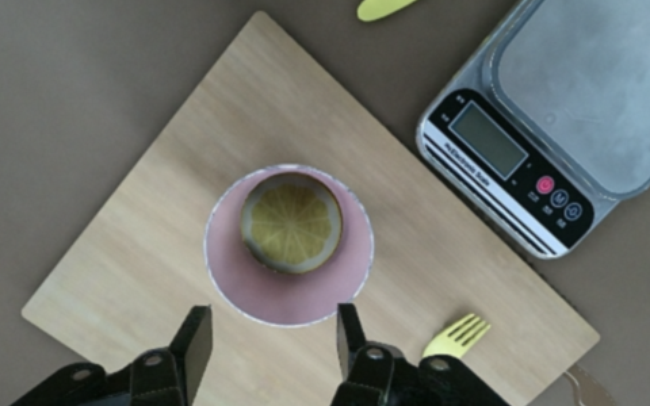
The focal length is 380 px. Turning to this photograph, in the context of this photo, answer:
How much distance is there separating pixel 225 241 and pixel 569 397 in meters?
0.317

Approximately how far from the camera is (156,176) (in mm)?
240

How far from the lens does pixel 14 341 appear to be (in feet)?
0.895

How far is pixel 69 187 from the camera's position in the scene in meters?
0.256

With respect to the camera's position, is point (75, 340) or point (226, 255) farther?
point (75, 340)

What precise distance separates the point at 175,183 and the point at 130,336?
4.51 inches

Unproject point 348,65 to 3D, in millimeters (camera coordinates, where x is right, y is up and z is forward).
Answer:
(15, 89, 254)

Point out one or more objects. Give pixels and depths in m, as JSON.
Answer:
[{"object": "yellow fork", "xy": [440, 348], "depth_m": 0.272}, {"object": "yellow lemon slice", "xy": [290, 215], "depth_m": 0.210}]

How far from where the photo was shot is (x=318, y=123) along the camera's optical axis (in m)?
0.241

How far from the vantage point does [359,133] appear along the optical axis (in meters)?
0.244

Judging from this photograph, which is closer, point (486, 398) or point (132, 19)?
point (486, 398)

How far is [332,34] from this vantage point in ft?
0.819

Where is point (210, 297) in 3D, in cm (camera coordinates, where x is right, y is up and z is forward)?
(-7.9, -6.5, 25.7)

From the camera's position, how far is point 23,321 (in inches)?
10.65

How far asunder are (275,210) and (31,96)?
0.179 metres

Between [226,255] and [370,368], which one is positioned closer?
[370,368]

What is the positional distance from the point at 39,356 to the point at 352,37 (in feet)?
1.057

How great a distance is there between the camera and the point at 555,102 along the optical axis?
0.766ft
